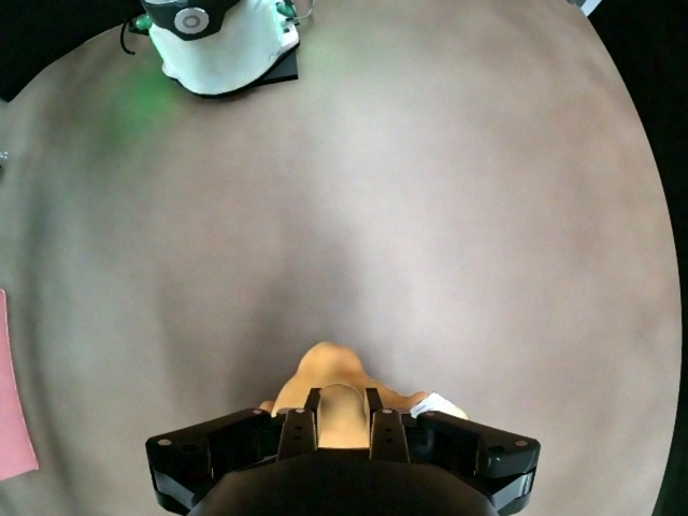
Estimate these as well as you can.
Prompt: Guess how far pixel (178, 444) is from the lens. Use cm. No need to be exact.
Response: 8 centimetres

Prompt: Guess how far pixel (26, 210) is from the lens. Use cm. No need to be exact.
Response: 34 centimetres

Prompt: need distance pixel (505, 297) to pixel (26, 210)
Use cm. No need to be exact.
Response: 71 centimetres

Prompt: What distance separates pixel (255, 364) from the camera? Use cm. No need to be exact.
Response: 31 centimetres

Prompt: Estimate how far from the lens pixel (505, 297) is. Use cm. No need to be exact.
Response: 32 centimetres

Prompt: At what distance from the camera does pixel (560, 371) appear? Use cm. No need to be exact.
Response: 31 centimetres

